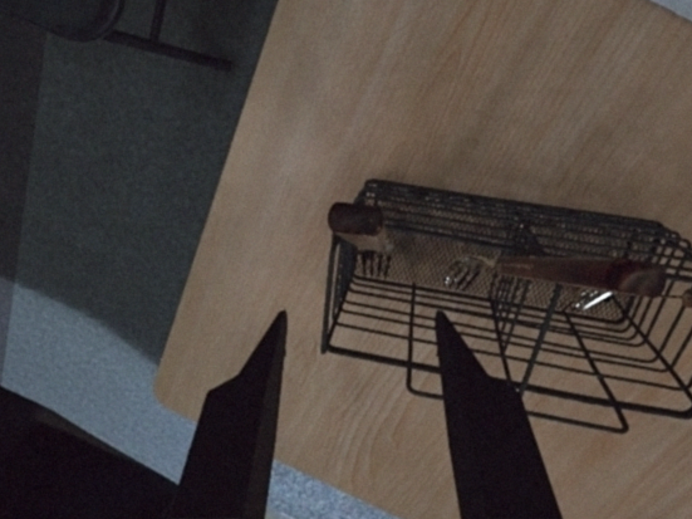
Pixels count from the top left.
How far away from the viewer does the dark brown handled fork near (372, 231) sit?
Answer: around 5.4 inches
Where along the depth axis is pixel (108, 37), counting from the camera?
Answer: around 27.7 inches
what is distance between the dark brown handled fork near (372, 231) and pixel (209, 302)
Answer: around 12.1 inches
